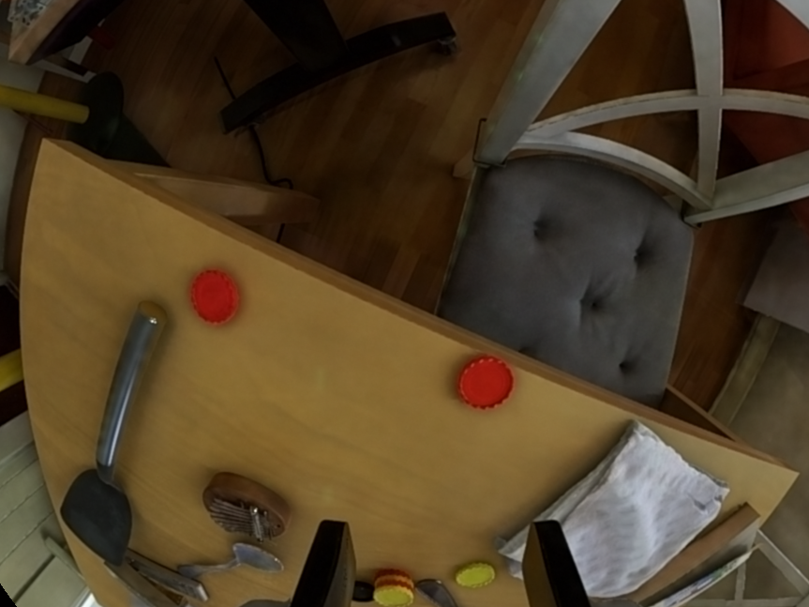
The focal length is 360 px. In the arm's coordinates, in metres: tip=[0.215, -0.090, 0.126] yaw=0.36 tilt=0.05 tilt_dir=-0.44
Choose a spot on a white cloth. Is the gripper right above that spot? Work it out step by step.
White cloth: at (666, 493)
Spot straight below the gripper: (430, 364)
Error right in the picture ≈ 0.176 m
Error up in the picture ≈ -0.110 m
Picture right, in the arm's axes = (cos(yaw), sin(yaw)) = (cos(0.36), sin(0.36)) = (0.936, 0.352)
Picture up, in the arm's axes = (-sin(yaw), cos(yaw)) = (-0.352, 0.936)
Move = error right × picture right + error up × picture up = 0.176 × (0.936, 0.352) + (-0.110) × (-0.352, 0.936) = (0.203, -0.041) m
New position = tip + move = (0.215, -0.090) + (0.203, -0.041) = (0.418, -0.131) m
Distance to move = √(0.203² + (-0.041)²) = 0.207 m
Lined up (within 0.02 m)? 0.207 ≥ 0.02, so no
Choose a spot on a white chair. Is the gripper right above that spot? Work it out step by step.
White chair: at (531, 83)
Spot straight below the gripper: (430, 364)
Error right in the picture ≈ 0.082 m
Error up in the picture ≈ 0.192 m
Picture right, in the arm's axes = (cos(yaw), sin(yaw)) = (cos(0.36), sin(0.36)) = (0.936, 0.352)
Picture up, in the arm's axes = (-sin(yaw), cos(yaw)) = (-0.352, 0.936)
Move = error right × picture right + error up × picture up = 0.082 × (0.936, 0.352) + 0.192 × (-0.352, 0.936) = (0.009, 0.209) m
New position = tip + move = (0.215, -0.090) + (0.009, 0.209) = (0.224, 0.119) m
Distance to move = √(0.009² + 0.209²) = 0.209 m
Lined up (within 0.02 m)? 0.209 ≥ 0.02, so no
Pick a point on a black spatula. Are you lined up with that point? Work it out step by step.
Black spatula: at (103, 529)
Spot straight below the gripper: (430, 364)
Error right in the picture ≈ -0.341 m
Error up in the picture ≈ -0.200 m
Picture right, in the arm's axes = (cos(yaw), sin(yaw)) = (cos(0.36), sin(0.36)) = (0.936, 0.352)
Picture up, in the arm's axes = (-sin(yaw), cos(yaw)) = (-0.352, 0.936)
Move = error right × picture right + error up × picture up = -0.341 × (0.936, 0.352) + (-0.200) × (-0.352, 0.936) = (-0.249, -0.307) m
New position = tip + move = (0.215, -0.090) + (-0.249, -0.307) = (-0.034, -0.397) m
Distance to move = √((-0.249)² + (-0.307)²) = 0.395 m
Lined up (within 0.02 m)? 0.395 ≥ 0.02, so no
